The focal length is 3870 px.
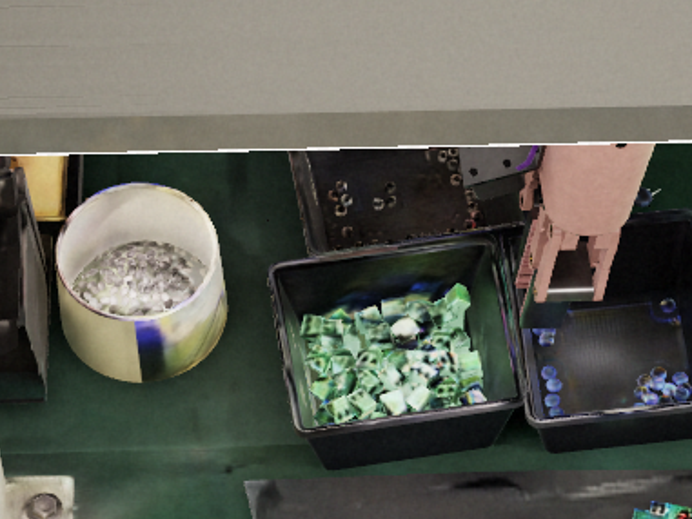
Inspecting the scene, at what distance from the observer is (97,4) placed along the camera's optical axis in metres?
1.213

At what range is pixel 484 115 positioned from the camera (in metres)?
1.191

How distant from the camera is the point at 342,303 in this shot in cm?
195.5

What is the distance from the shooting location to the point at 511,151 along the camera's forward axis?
1762mm

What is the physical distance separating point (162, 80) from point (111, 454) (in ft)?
2.472

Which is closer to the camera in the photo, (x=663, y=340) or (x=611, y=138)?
(x=611, y=138)

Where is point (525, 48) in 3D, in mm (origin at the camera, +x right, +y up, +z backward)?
(56, 66, -1201)

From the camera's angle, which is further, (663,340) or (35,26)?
(663,340)

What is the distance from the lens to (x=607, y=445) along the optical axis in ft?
6.313

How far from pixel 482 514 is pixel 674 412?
4.30 inches

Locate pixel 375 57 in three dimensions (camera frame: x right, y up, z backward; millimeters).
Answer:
(9, 63, -1200)

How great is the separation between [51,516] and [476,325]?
0.767 feet

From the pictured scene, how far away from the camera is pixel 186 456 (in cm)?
193.1

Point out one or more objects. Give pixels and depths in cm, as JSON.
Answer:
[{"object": "round container", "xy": [109, 209], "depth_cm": 195.9}]

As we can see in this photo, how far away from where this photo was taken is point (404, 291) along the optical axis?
1.954m

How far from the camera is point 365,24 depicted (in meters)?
1.207

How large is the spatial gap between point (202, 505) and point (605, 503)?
0.653 feet
